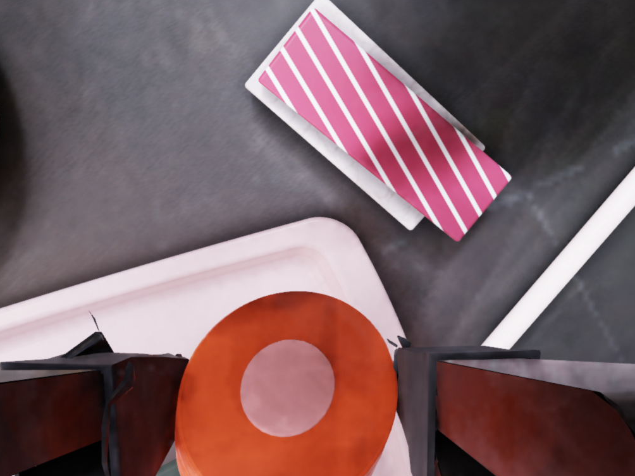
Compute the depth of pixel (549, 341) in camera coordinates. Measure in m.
0.217 m
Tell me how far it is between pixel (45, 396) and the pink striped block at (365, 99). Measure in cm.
12.6 cm
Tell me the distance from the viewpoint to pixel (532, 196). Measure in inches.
8.1 in
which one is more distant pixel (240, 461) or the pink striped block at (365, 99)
the pink striped block at (365, 99)
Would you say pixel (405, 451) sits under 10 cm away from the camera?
nope
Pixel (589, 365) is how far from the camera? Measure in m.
0.059 m
